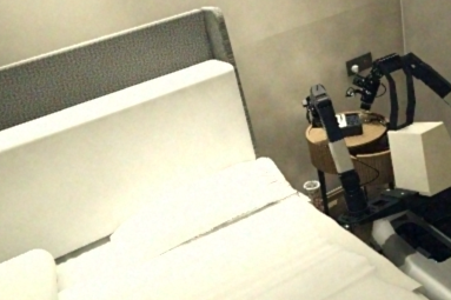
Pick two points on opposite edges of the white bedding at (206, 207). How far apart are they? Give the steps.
Real size ≈ 73.9 cm
Endpoints: (112, 243), (284, 178)
Apparent size = √((284 − 112)² + (243 − 178)²) = 184 px
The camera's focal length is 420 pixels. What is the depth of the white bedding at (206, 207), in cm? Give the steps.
Distance from the camera = focal length × real size / apparent size = 420 × 73.9 / 184 = 168.7 cm
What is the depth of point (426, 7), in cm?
221.0
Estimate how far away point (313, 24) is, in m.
2.152
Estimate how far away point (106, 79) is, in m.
1.731
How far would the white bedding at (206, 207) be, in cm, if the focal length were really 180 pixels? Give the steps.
Distance from the camera = focal length × real size / apparent size = 180 × 73.9 / 184 = 72.3 cm
